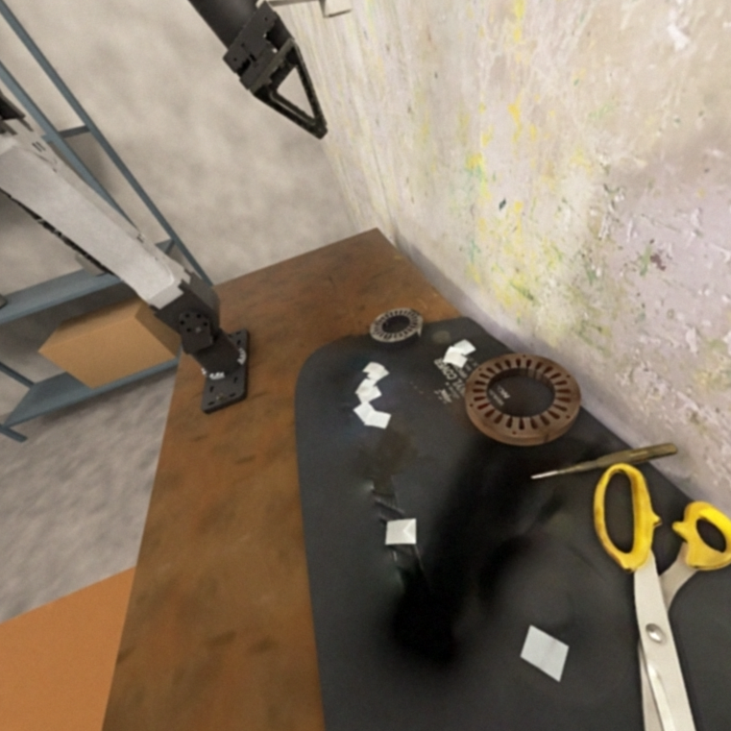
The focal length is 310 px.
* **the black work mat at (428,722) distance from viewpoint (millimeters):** 192
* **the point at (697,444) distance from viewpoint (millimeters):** 234
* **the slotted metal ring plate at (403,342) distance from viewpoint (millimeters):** 481
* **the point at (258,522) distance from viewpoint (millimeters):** 358
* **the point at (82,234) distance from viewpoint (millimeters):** 429
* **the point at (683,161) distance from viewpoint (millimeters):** 190
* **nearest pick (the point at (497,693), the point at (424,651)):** point at (497,693)
